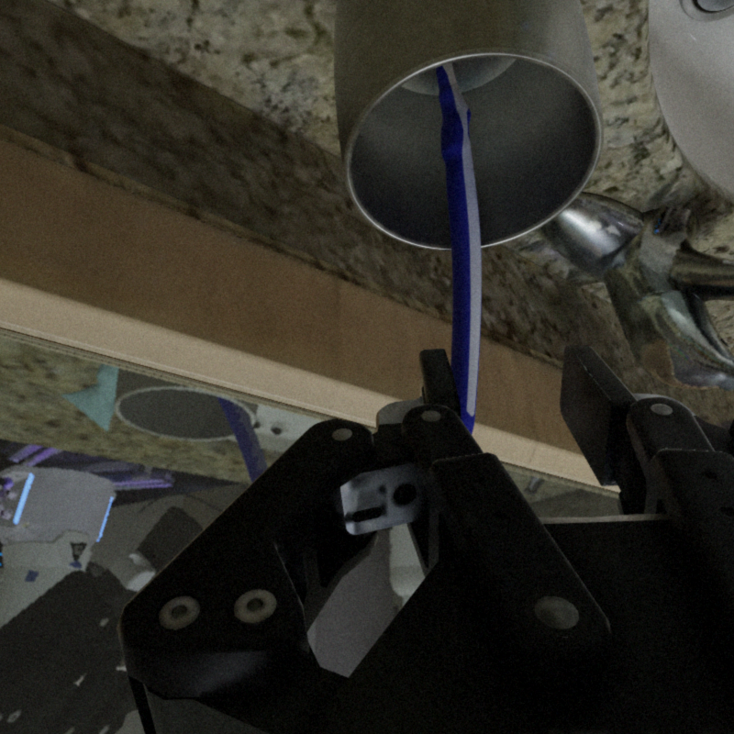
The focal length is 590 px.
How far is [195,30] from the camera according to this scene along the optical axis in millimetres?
250

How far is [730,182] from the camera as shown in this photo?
0.398m

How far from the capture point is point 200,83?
0.893 ft

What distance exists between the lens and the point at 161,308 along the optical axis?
214 mm

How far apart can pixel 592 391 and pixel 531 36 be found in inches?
3.63

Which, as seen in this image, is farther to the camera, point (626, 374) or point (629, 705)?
point (626, 374)

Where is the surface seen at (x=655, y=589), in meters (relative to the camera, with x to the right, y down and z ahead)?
(0.039, 0.030, 0.080)

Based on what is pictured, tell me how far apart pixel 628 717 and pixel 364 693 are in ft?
0.093

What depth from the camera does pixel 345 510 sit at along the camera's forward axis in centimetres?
11.7

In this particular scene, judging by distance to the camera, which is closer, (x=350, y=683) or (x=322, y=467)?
(x=350, y=683)

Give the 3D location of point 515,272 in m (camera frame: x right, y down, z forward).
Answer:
(0.095, -0.061, 0.375)

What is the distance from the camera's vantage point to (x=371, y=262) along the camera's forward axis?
0.294 m

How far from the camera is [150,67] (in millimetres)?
257

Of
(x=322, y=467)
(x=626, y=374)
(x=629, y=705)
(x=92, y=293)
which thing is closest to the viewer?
(x=629, y=705)

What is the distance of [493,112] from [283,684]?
0.228 m

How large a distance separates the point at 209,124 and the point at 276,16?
55mm

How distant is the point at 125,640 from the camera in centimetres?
7.6
